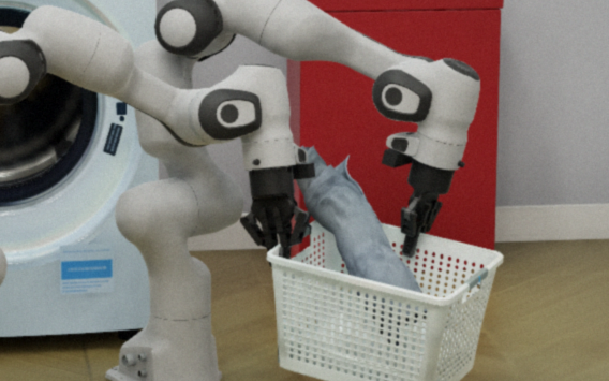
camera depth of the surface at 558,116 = 5.7 meters
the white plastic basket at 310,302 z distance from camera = 4.6 meters
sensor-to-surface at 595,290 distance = 5.4 meters
